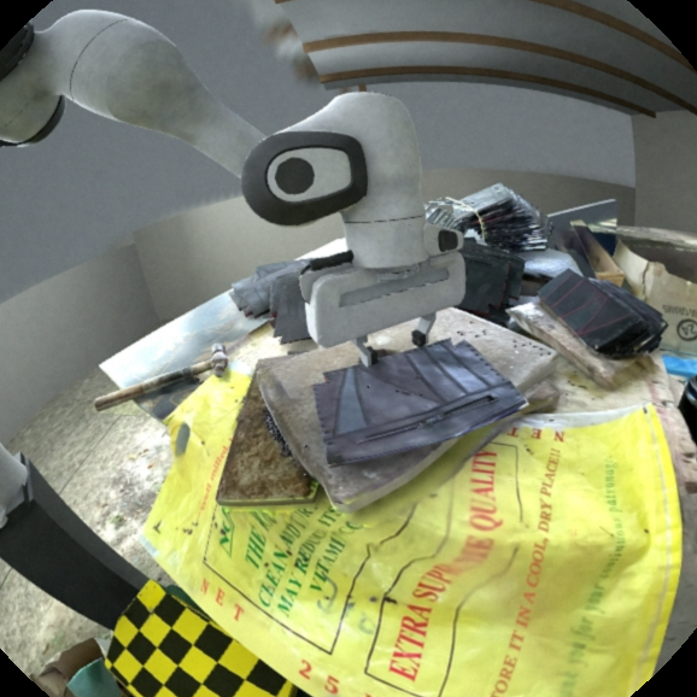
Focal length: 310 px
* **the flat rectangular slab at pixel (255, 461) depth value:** 30.6 centimeters
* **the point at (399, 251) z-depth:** 28.2 centimeters
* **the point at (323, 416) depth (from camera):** 30.0 centimeters
